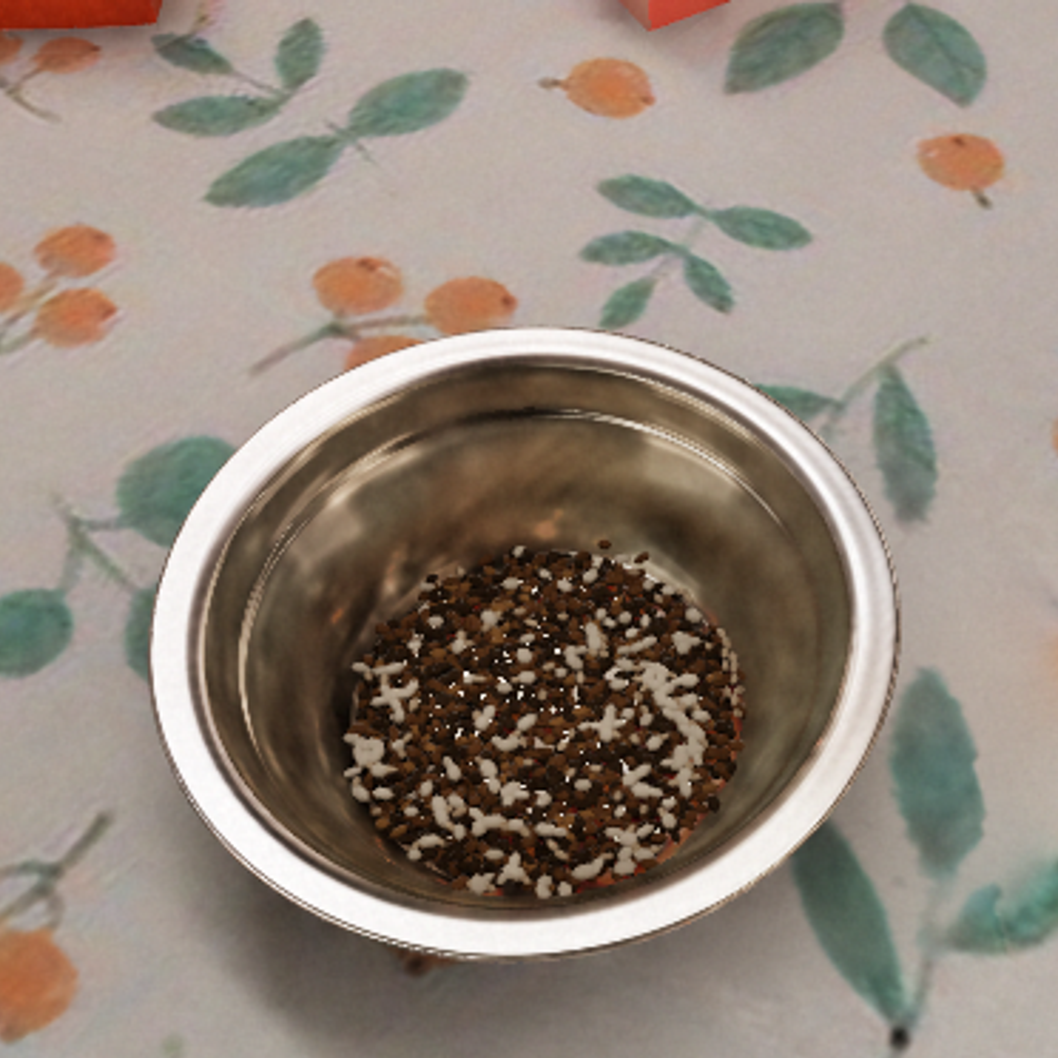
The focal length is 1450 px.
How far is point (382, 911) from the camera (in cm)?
23.2
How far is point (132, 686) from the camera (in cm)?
30.4
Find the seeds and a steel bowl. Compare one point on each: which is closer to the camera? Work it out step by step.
Seeds: pixel (533, 709), depth ≈ 29.8 cm
Steel bowl: pixel (226, 666), depth ≈ 26.4 cm
Comparison: 26.4 < 29.8
Closer: steel bowl
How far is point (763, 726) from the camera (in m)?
0.287
